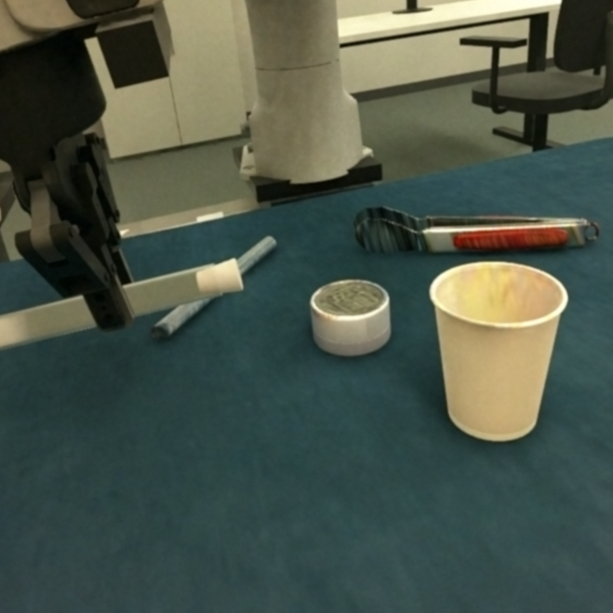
Tell me the actual length of the white paper cup seen at x=502, y=387.
(1) 53 millimeters
(2) 27 millimeters
(3) 106 millimeters
(4) 210 millimeters
(3) 106 millimeters
Give your best guess for how wide the small white jar seen at x=361, y=303 is.
(1) 17 millimeters
(2) 39 millimeters
(3) 26 millimeters
(4) 58 millimeters
(4) 58 millimeters
narrower than 35 millimeters, the white paper cup seen at x=502, y=387?
(1) No
(2) Yes
(1) No
